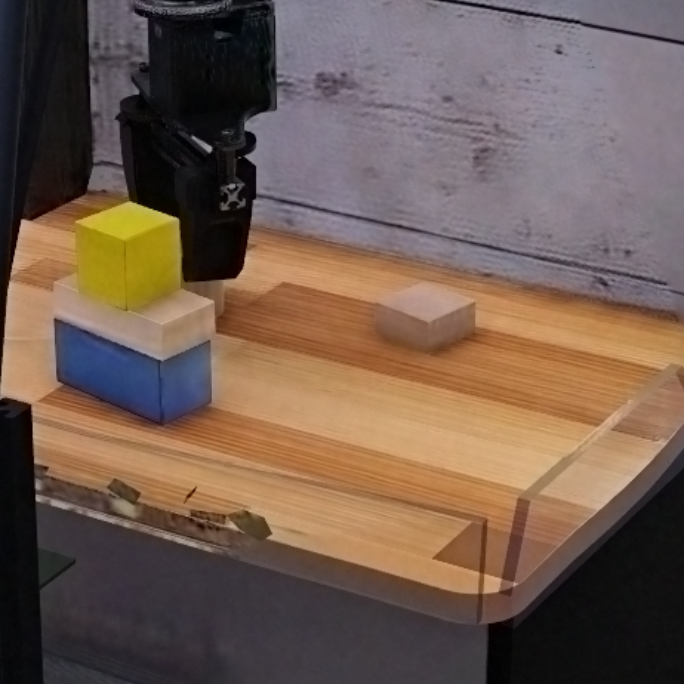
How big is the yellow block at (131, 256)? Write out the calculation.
Physical size ≈ 3.9 cm
Opposite edges: (77, 256), (180, 256)
Size in the image = 180 − 77 = 103 px
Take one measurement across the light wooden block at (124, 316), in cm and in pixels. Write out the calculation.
Physical size ≈ 6.7 cm
Opposite edges: (53, 306), (215, 331)
Size in the image = √((215 − 53)² + (331 − 306)²) = 164 px
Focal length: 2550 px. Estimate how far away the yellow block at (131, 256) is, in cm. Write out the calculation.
Distance = focal length × physical size ÷ size in the image = 2550 × 3.9 ÷ 103 = 96.6 cm
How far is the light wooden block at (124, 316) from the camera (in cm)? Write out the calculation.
Distance = focal length × physical size ÷ size in the image = 2550 × 6.7 ÷ 164 = 104.2 cm
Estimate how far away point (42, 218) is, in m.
1.172
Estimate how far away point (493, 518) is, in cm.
90.2
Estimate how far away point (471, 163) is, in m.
1.093
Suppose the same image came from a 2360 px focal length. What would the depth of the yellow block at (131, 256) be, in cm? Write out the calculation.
Distance = focal length × physical size ÷ size in the image = 2360 × 3.9 ÷ 103 = 89.4 cm
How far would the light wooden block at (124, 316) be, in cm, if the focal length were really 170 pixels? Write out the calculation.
Distance = focal length × physical size ÷ size in the image = 170 × 6.7 ÷ 164 = 6.9 cm
